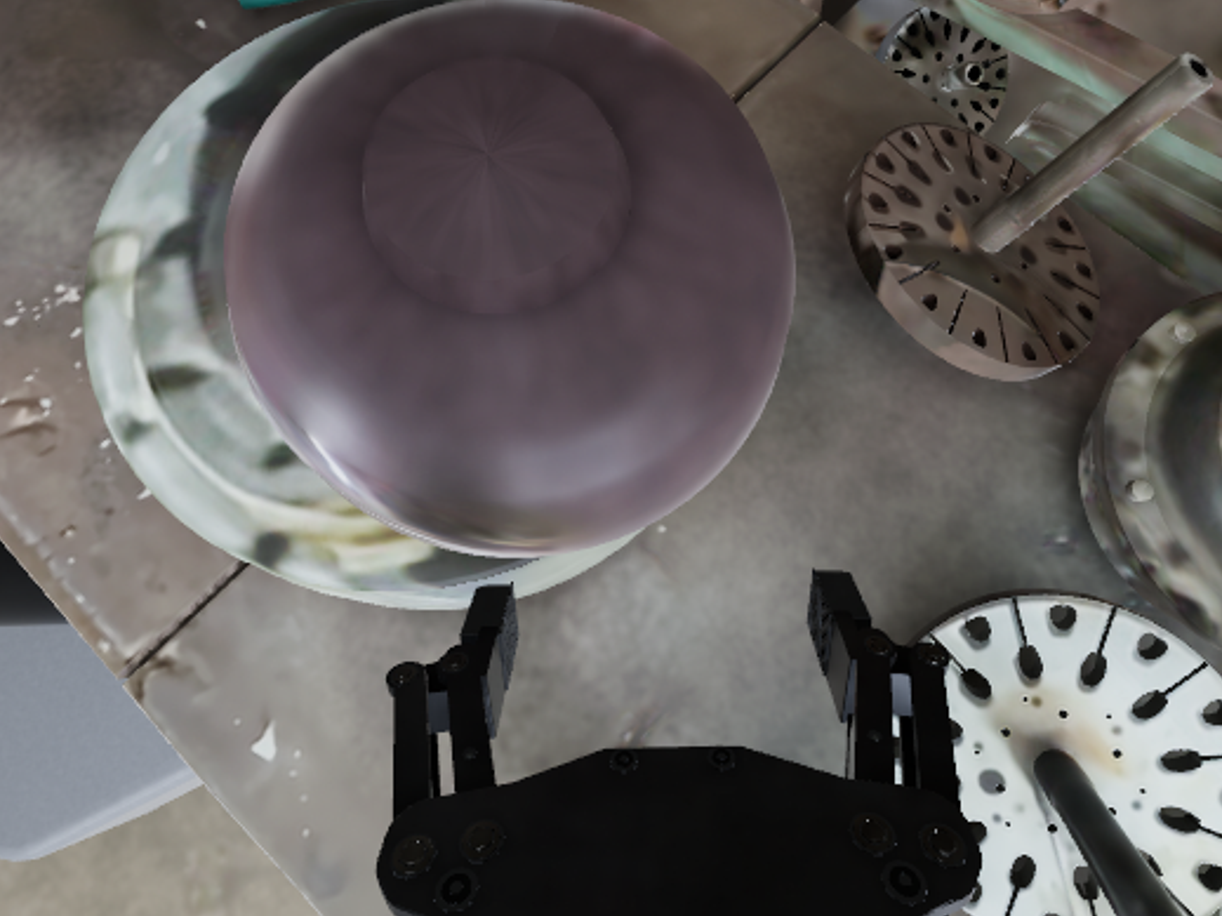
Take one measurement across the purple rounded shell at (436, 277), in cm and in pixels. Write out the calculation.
Real size ~ 16.2 cm
Endpoints: (226, 277), (795, 277)
Apparent size = 795 - 226 = 569 px
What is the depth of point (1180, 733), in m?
0.267
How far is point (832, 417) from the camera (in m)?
0.351
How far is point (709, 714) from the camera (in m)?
0.315
